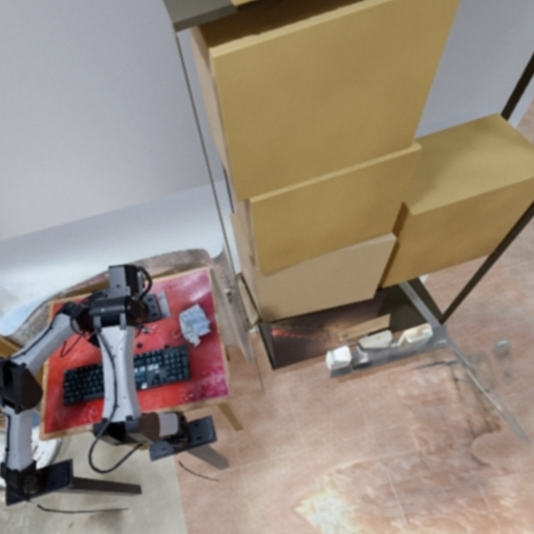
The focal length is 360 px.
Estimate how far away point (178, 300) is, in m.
1.357
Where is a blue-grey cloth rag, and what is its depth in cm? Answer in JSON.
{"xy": [195, 321], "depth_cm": 123.8}
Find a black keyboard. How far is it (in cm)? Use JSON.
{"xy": [169, 368], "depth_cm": 119.4}
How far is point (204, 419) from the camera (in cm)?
110.8
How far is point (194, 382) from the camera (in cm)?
119.8
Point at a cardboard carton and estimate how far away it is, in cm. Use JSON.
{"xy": [274, 289], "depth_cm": 112.5}
